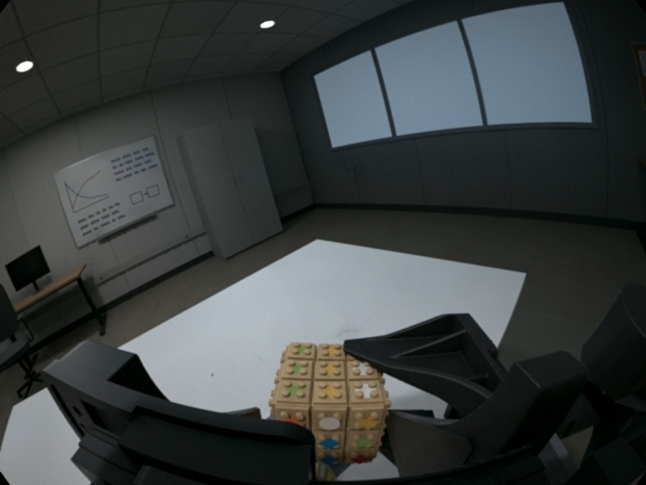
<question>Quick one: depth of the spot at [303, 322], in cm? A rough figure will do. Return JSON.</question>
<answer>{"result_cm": 59}</answer>
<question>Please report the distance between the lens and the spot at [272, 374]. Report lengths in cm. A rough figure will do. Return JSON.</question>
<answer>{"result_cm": 45}</answer>
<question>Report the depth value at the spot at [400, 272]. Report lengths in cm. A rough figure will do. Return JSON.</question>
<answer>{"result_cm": 68}</answer>
